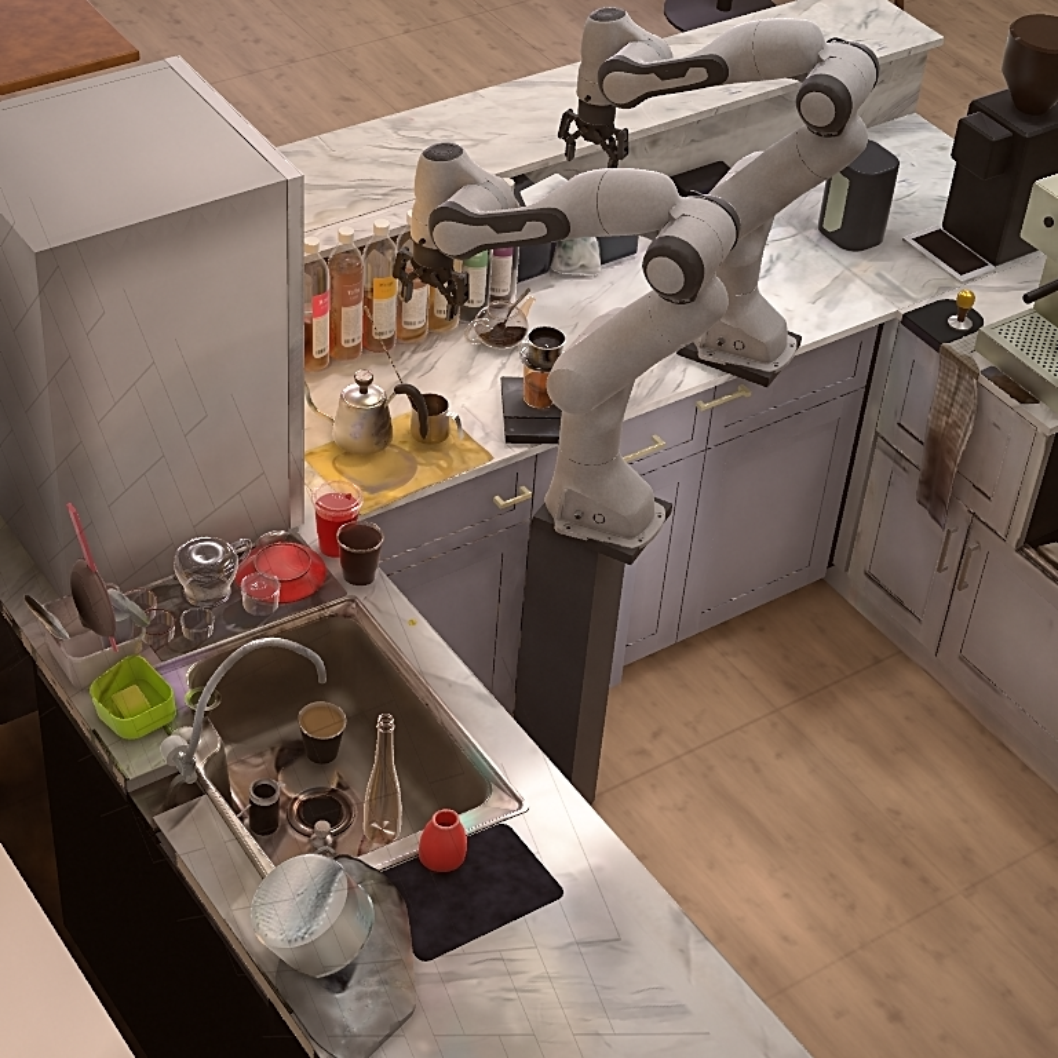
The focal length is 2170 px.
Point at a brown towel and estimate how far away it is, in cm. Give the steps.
Position in the image: (941, 437)
Endpoints: (933, 520), (966, 336)
Span in pixels = sqrt((966 - 933)^2 + (520 - 336)^2) = 187 px
Real span ≈ 41.5 cm
Depth = focal length * real span / span in pixels = 2170 * 41.5 / 187 = 481.6 cm
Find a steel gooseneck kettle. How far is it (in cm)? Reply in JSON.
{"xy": [354, 431], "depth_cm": 405.7}
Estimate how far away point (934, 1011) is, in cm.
423.0
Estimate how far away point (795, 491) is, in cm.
478.4
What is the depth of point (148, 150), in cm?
346.2
